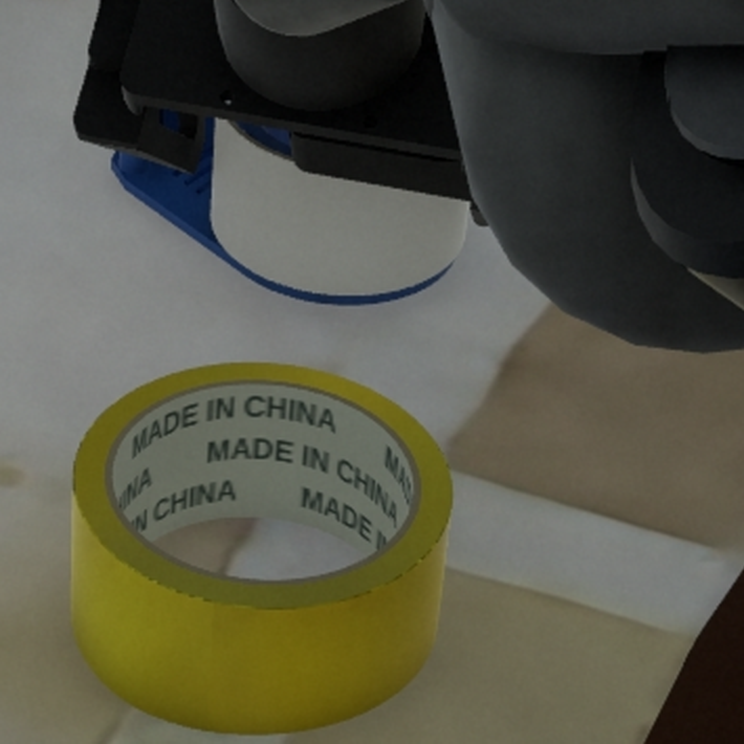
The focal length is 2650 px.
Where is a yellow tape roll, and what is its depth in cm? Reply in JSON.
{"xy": [342, 436], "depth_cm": 70.0}
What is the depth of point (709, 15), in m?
0.307
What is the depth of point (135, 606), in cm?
64.4
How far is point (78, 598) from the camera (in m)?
0.672
